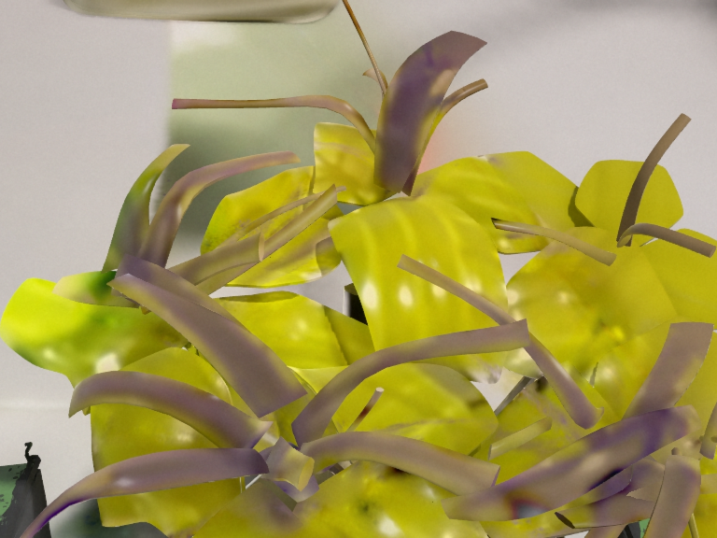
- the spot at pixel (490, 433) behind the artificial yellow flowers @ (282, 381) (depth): 22 millimeters
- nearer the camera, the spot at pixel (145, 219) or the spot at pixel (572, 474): the spot at pixel (572, 474)
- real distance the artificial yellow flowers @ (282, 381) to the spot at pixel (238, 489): 17 millimeters
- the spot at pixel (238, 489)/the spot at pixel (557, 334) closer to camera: the spot at pixel (238, 489)
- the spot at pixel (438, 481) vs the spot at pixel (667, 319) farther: the spot at pixel (667, 319)
